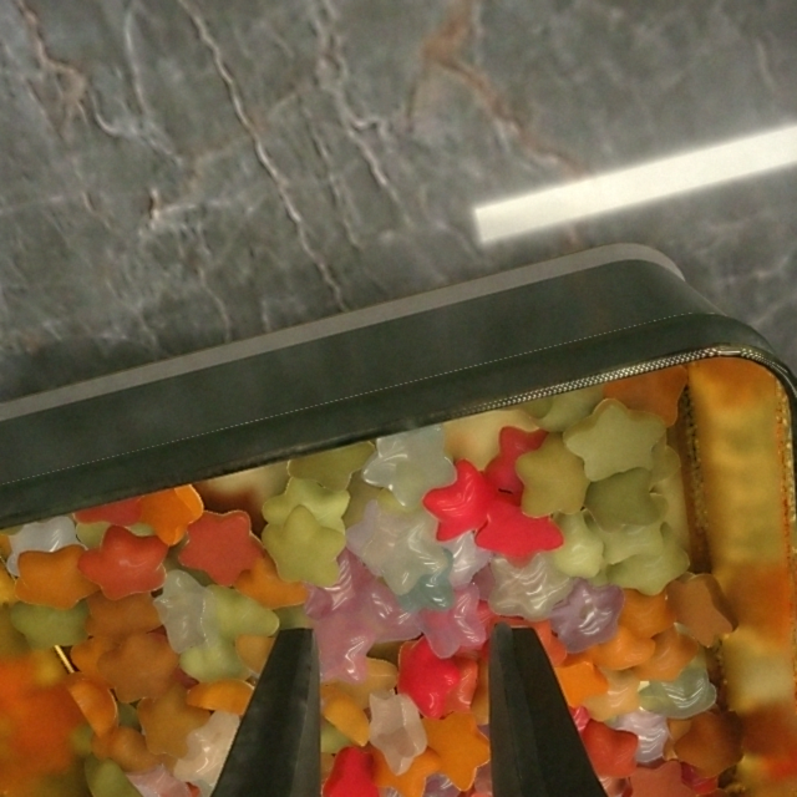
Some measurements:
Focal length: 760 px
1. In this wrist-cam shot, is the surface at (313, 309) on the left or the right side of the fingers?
Left.
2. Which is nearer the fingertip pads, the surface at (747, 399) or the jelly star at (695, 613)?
The surface at (747, 399).
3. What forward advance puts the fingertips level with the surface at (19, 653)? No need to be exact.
About 6 cm.
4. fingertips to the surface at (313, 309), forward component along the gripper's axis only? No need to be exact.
About 7 cm.
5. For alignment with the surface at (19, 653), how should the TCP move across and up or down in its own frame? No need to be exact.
Left by 9 cm, down by 5 cm.
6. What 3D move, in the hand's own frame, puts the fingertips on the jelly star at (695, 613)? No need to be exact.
Right by 7 cm, down by 4 cm, forward by 6 cm.
